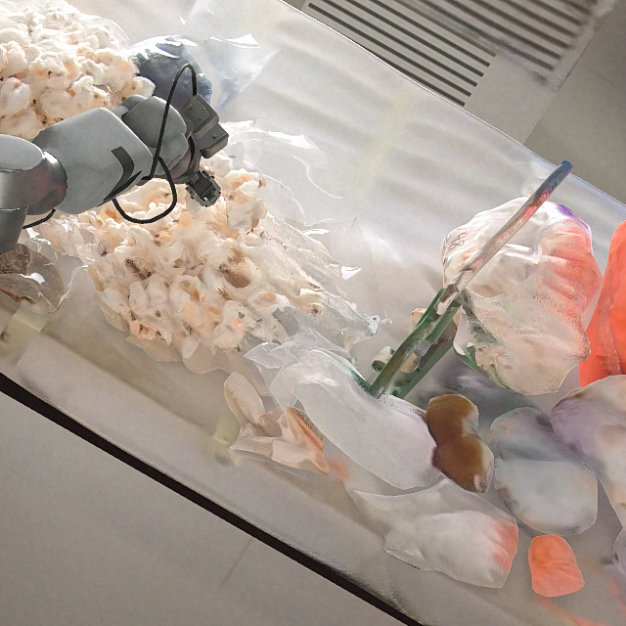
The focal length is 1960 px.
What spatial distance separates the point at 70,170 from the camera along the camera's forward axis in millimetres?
2263

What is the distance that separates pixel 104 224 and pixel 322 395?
426 millimetres

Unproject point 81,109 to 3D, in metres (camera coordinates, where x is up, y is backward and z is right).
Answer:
(0.312, -3.001, -0.354)

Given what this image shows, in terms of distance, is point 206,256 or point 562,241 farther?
point 562,241

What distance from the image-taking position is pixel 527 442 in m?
2.95

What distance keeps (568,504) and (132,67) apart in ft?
3.23

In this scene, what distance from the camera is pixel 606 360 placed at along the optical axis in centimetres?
303.6

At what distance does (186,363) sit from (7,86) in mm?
525

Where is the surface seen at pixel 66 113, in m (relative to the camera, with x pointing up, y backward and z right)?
(0.304, -2.994, -0.377)

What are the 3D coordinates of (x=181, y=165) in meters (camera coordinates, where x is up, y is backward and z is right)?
(0.190, -2.538, -0.170)

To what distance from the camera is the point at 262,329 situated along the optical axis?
2.79 meters

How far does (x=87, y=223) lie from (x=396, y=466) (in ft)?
1.86

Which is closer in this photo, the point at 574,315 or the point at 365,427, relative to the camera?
the point at 365,427

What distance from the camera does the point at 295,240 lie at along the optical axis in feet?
9.78

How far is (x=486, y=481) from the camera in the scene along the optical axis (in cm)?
284.0

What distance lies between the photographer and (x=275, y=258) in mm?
2852

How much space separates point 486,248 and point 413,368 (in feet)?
0.72

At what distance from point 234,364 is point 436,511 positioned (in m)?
0.36

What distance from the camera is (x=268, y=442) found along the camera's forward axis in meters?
2.76

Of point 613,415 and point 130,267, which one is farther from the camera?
point 613,415

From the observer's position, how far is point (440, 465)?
2.85 m
